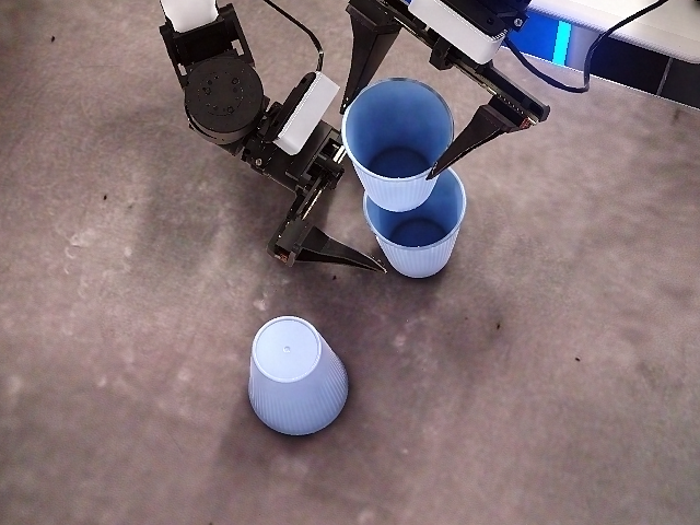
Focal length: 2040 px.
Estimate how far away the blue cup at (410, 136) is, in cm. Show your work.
Physical size ≈ 8.3 cm
Endpoints: (353, 165), (452, 116)
Size in pixels = √((452 - 353)² + (165 - 116)²) = 110 px
Distance = focal length × physical size / size in pixels = 2040 × 8.3 / 110 = 153.9 cm
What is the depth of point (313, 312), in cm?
172.4
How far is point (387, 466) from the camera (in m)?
1.675
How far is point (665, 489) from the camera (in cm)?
165.4
